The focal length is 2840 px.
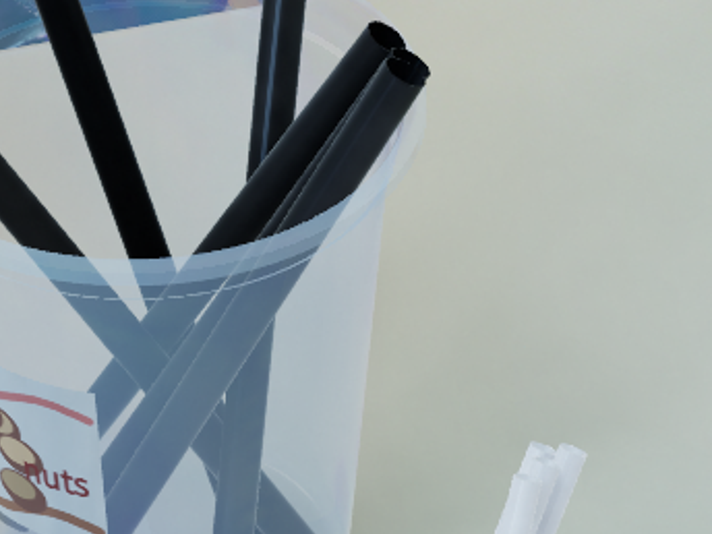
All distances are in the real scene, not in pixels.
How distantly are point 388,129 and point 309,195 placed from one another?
27 mm

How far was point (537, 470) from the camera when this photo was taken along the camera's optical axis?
578mm

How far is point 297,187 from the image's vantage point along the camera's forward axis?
0.712m

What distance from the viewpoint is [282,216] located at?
71.5 centimetres

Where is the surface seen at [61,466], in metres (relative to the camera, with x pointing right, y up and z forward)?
(-0.074, -0.050, 0.709)

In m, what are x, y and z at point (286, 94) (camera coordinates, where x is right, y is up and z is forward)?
(-0.018, 0.045, 0.740)

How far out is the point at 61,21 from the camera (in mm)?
741

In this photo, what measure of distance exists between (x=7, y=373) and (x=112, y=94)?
9.5 cm

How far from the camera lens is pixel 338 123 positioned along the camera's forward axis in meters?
0.712

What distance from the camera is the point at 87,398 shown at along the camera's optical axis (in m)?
0.689

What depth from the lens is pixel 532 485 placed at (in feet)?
1.880

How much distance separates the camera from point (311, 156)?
2.357ft

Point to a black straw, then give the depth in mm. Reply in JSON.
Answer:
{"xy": [102, 106], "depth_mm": 749}

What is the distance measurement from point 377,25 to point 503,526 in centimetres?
17.3
